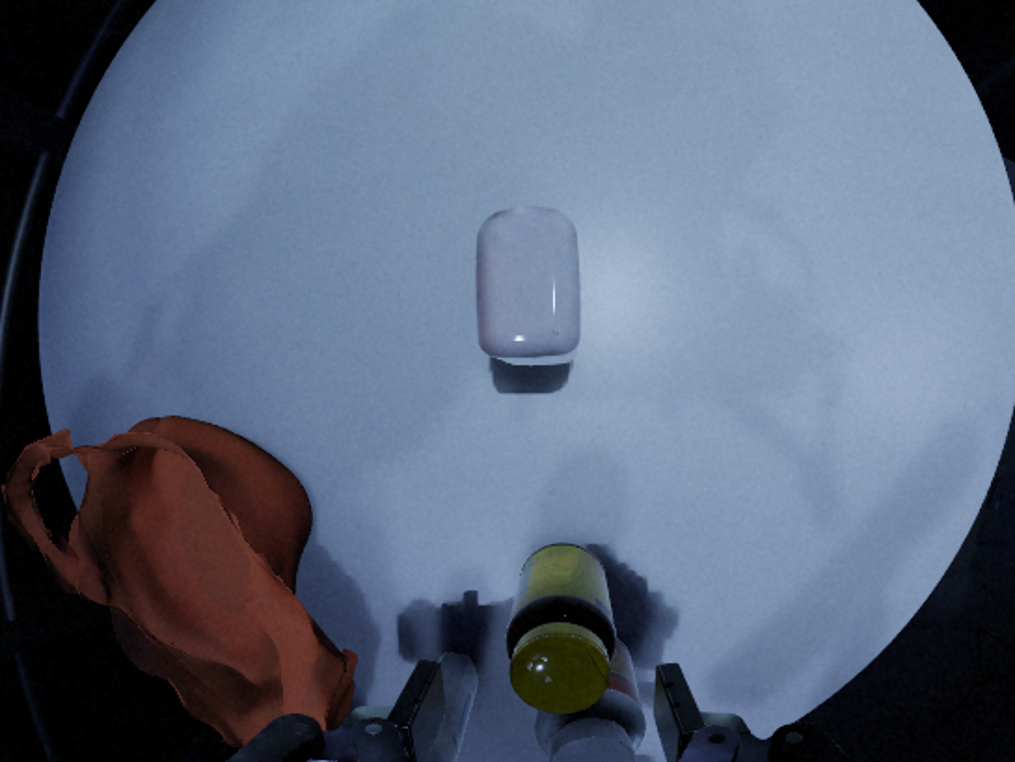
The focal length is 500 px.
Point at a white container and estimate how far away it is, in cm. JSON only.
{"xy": [524, 310], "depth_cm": 18.6}
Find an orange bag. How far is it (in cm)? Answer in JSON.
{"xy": [149, 554], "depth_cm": 24.9}
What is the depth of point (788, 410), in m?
0.278
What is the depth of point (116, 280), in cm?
28.9
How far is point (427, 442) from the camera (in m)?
0.278
